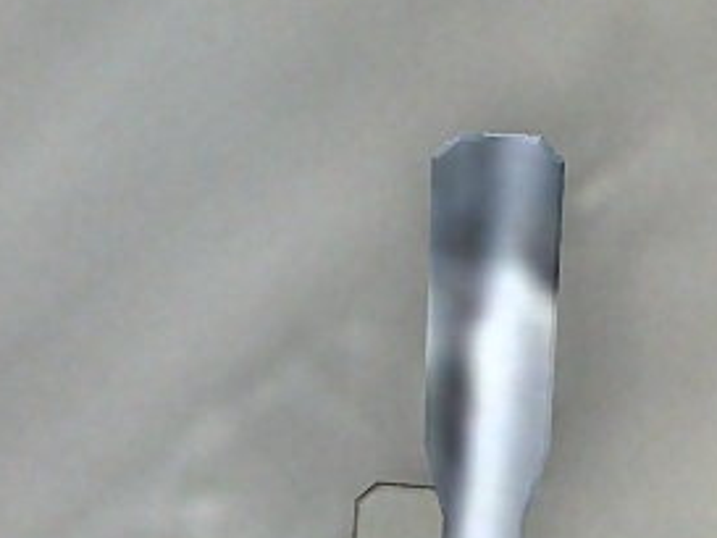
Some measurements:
The camera's distance to the point at (x=686, y=101) is greater than its distance to the point at (x=463, y=137) by 2.9 cm.
The picture puts the point at (x=292, y=473) at a depth of 15.1 cm.
In camera coordinates, the point at (x=361, y=255) has a depth of 14.7 cm.
The point at (x=245, y=505) sits 15.1 cm from the camera.
